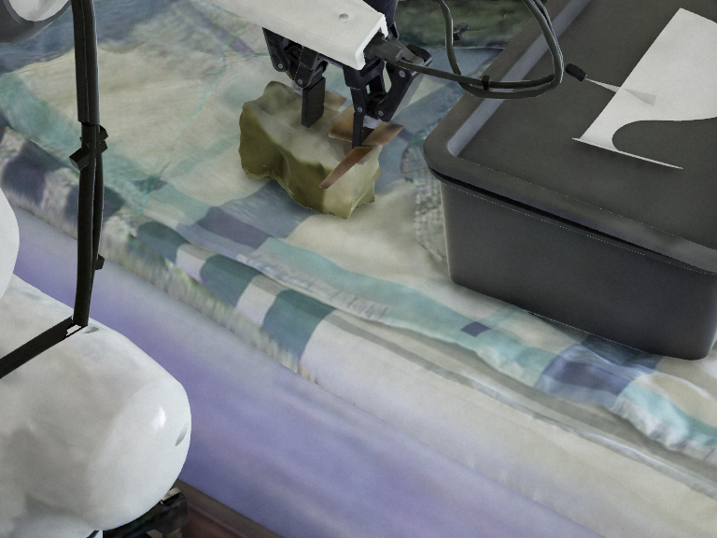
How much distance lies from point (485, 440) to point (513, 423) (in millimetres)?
24

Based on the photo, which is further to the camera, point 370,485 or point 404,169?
point 404,169

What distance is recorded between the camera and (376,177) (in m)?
1.541

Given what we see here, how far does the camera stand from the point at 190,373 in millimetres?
1499

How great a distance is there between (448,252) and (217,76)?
0.958 feet

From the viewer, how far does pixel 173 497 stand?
1519mm

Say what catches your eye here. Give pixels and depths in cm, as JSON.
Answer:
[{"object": "white card", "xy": [694, 57], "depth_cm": 153.2}]

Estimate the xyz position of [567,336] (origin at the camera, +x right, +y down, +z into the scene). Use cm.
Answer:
(15.1, 4.9, 144.7)

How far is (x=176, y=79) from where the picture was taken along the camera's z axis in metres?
1.656

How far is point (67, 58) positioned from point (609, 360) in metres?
0.531

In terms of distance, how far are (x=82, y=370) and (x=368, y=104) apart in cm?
44.6

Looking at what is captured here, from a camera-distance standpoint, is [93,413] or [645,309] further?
[645,309]

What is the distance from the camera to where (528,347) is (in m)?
1.423

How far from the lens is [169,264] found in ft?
4.898

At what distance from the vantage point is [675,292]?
1.385 meters

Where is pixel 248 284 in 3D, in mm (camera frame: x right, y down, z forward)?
(-81, 11, 1468)

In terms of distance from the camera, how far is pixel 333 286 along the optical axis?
1465mm

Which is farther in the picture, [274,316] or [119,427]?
[274,316]
